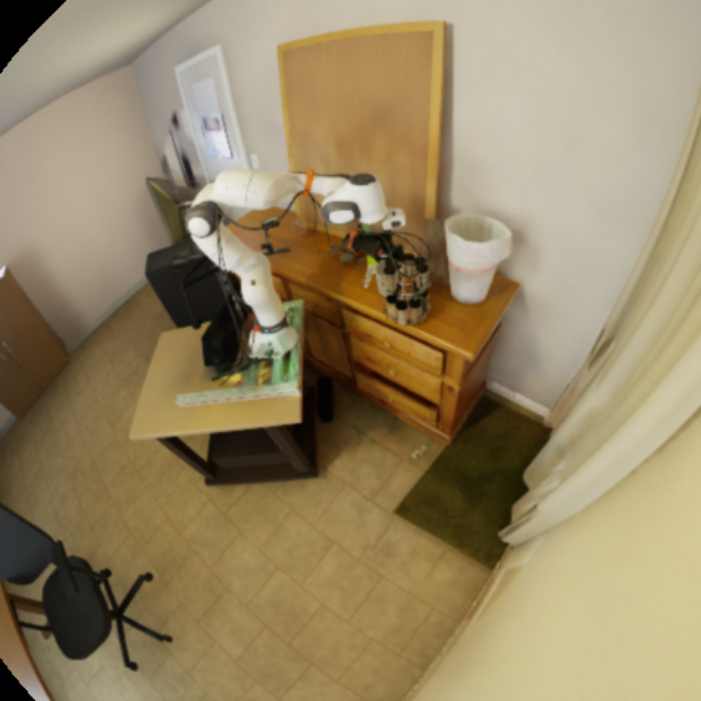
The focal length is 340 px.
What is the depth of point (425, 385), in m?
1.595
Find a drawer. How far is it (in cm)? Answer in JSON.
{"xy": [376, 332], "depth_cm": 150.8}
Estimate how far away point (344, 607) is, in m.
1.374
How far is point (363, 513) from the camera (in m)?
1.687
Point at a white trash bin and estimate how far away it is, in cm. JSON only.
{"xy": [472, 293], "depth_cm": 131.0}
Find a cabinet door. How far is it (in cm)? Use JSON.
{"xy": [329, 341], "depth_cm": 190.4}
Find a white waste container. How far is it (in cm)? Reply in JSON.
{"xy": [488, 237], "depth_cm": 127.1}
